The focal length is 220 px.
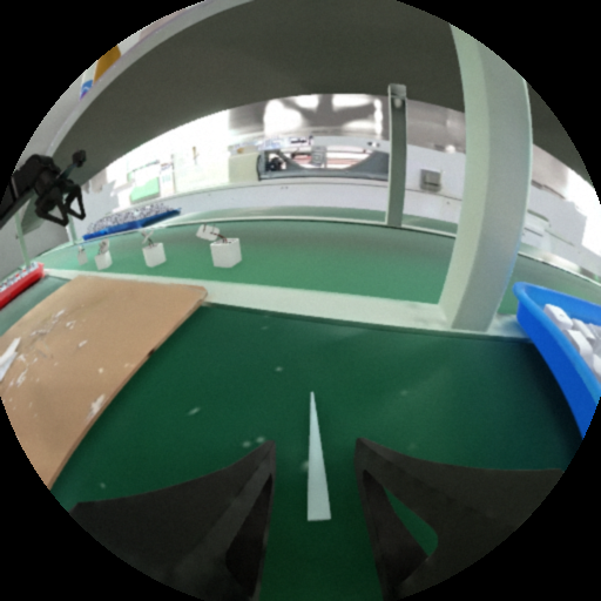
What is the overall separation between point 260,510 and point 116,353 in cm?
14.0

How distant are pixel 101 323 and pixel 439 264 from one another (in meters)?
0.430

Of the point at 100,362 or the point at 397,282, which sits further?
the point at 397,282

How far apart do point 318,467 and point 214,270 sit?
254 mm

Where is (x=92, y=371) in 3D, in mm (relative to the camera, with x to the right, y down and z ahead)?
(-146, 50, 96)

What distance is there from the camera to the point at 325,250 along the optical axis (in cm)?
32.2

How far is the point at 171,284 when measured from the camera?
8.08 inches

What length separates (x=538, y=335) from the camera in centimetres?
10.0

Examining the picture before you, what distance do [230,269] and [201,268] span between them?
0.048 m

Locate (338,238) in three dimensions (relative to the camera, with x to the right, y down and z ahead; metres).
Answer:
(0.070, -0.113, 0.385)

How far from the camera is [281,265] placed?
271 millimetres

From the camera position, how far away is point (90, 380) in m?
0.090

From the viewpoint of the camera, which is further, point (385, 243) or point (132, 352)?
point (385, 243)

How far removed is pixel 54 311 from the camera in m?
0.160

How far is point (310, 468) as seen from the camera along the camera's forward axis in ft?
0.222

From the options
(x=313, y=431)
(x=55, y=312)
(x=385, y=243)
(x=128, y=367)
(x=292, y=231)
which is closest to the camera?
(x=313, y=431)

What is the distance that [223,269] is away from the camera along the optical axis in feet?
0.878

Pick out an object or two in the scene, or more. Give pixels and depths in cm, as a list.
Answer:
- white plug housing (155, 255): 29.2 cm
- brown cardboard board (82, 321): 14.6 cm
